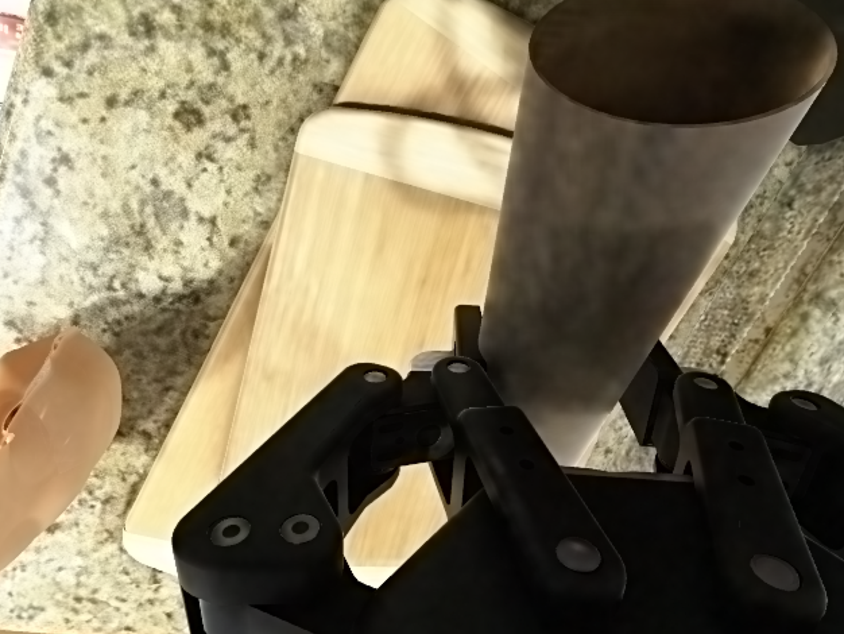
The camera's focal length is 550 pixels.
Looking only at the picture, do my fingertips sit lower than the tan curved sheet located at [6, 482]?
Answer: no
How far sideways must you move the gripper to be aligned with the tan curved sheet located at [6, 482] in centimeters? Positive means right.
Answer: -20.3
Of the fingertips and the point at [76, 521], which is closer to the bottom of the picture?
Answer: the point at [76, 521]
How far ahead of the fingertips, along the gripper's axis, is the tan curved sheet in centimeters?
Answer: 0.9
